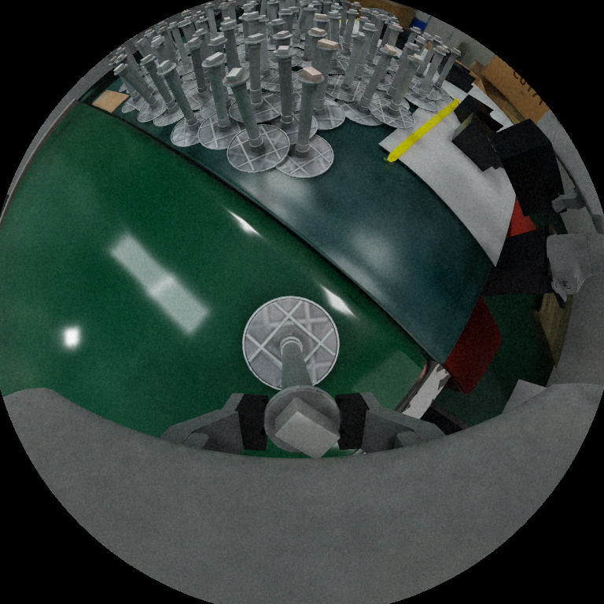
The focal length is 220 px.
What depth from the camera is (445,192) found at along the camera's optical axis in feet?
0.92

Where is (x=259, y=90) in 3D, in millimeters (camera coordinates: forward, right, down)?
(214, -66, -324)

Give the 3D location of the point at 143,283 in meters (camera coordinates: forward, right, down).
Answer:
(0.235, -0.211, -0.025)

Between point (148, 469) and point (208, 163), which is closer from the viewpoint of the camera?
point (148, 469)

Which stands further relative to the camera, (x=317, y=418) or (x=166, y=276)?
(x=166, y=276)

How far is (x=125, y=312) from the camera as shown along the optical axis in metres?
0.23

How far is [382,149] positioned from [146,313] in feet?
1.43

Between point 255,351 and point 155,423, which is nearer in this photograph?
point 255,351

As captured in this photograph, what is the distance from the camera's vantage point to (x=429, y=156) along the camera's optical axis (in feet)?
0.92

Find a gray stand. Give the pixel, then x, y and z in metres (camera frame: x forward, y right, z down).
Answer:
[287,351], at (0.155, -0.011, 0.036)

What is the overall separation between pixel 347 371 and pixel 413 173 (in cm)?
33.1

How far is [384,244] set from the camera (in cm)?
27.9

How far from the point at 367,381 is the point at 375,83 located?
45.8 cm

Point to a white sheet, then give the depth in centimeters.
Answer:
[474,198], 28.8 centimeters

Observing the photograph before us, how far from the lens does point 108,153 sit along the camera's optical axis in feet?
0.74

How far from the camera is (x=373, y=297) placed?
277mm

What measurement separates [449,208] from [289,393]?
15.50 inches

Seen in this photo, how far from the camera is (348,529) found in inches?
0.65

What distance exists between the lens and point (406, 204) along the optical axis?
28.4 centimetres
